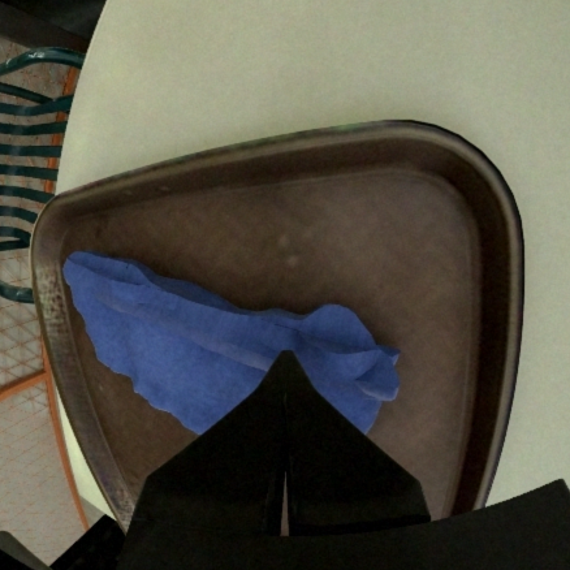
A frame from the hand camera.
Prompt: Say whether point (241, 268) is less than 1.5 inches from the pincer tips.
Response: no

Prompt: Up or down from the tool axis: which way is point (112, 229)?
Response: up

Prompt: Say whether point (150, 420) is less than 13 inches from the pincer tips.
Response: yes

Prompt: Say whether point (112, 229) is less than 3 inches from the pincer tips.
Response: no

